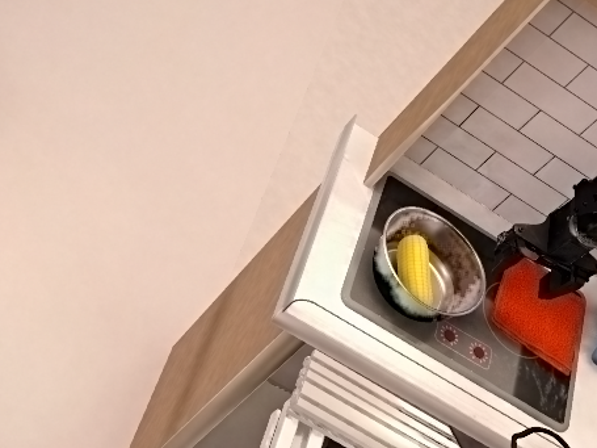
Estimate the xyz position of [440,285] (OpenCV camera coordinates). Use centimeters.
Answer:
(14.4, 6.3, 117.8)

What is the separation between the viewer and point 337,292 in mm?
1112

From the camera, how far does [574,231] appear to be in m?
1.034

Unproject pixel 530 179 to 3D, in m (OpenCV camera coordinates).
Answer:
(0.248, -0.047, 1.240)

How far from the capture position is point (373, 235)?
1170 millimetres

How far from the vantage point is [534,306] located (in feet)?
4.012

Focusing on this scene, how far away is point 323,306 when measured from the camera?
1094 millimetres

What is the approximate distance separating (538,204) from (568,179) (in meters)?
0.050

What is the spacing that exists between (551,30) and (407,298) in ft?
0.942

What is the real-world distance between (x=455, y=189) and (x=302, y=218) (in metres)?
0.176

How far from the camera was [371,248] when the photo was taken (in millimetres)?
1160

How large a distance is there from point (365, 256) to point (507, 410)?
20.7 cm

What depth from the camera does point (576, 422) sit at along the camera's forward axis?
1.179m

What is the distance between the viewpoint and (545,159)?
121.6cm
